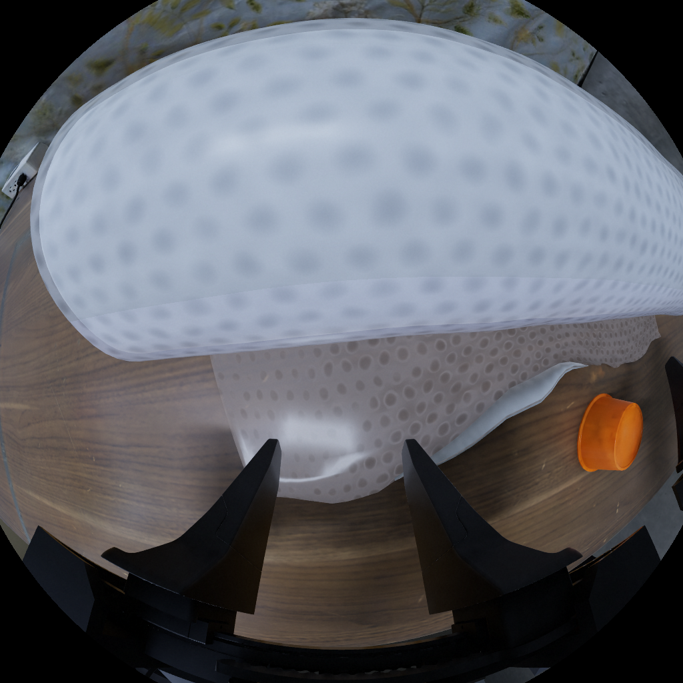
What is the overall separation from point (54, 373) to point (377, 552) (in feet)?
0.97

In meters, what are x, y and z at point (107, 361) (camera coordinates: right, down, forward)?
(-0.169, 0.014, 0.140)

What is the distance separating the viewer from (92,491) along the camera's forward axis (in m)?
0.12

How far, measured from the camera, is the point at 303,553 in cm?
12.3

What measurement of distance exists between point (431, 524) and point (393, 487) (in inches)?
2.54

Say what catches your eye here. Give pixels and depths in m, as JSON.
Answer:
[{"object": "white dotted roll", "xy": [285, 207], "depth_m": 0.040}, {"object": "orange cup", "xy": [618, 435], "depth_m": 0.099}]

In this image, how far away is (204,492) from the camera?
129 mm

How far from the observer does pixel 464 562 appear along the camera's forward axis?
4.7 centimetres

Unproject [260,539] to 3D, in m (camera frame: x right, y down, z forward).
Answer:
(-0.029, 0.071, 0.075)

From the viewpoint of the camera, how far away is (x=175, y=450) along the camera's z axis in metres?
0.13

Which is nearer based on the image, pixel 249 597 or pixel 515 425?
pixel 249 597

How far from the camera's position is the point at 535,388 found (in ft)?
0.41

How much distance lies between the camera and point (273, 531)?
12.5 centimetres

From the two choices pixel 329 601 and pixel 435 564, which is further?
pixel 329 601

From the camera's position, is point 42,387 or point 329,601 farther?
point 42,387

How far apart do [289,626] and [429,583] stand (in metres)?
0.15

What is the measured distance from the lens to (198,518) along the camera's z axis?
12.5cm

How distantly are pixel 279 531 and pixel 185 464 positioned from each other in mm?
69
